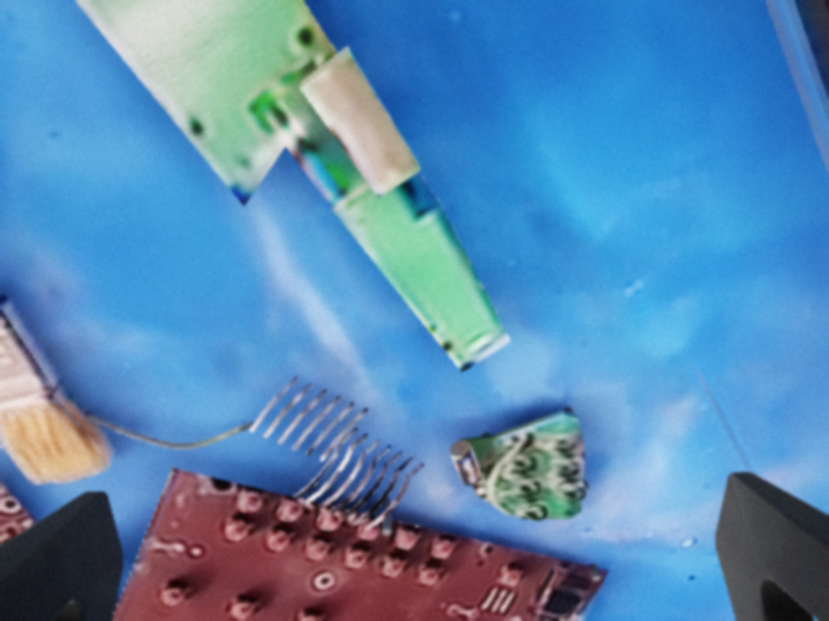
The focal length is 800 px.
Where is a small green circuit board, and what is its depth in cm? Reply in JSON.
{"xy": [531, 473], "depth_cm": 25.3}
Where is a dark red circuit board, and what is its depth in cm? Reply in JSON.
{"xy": [259, 576], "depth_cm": 25.5}
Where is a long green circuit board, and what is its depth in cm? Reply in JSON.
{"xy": [337, 130], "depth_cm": 17.0}
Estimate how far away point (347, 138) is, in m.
0.172
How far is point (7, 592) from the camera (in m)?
0.085
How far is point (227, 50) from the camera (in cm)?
16.7
